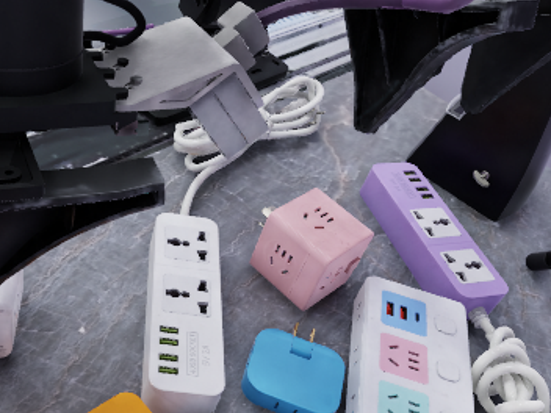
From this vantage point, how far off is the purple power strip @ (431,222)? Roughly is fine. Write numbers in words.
Fifty-nine centimetres
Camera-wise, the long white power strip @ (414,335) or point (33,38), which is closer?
Point (33,38)
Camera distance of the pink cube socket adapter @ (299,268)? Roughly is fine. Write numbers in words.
Forty-nine centimetres
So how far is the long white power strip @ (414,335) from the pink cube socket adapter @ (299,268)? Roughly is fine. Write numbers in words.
Nine centimetres
